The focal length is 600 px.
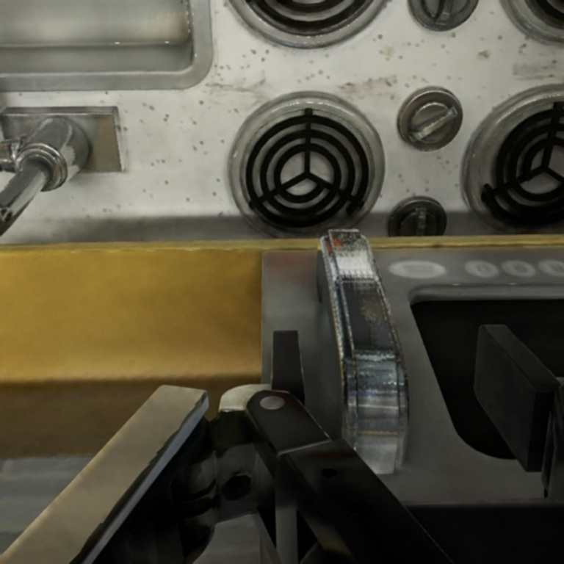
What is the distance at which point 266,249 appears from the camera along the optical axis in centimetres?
28.2

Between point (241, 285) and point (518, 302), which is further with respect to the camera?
point (241, 285)

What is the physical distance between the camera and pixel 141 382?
32.2cm

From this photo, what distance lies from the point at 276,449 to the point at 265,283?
0.512 feet

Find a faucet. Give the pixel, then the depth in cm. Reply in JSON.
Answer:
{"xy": [13, 206], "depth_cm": 37.4}

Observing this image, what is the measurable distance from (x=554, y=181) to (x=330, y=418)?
42.2cm

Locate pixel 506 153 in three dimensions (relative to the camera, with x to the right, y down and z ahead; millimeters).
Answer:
(185, -106, 499)

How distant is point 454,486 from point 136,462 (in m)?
0.10

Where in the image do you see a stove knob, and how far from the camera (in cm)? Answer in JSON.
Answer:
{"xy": [426, 123], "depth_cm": 48.7}

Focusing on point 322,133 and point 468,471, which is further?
point 322,133

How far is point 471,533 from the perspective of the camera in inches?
3.45

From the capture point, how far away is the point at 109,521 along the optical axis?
8.4 cm

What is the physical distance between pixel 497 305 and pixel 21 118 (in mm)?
391

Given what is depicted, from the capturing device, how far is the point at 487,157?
511 mm

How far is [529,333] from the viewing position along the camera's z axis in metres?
0.24

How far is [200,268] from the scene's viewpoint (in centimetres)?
28.6

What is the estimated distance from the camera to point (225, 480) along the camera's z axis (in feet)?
0.39

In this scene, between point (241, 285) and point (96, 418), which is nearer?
point (241, 285)

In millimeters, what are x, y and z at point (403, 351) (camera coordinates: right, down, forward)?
(44, 25, 218)
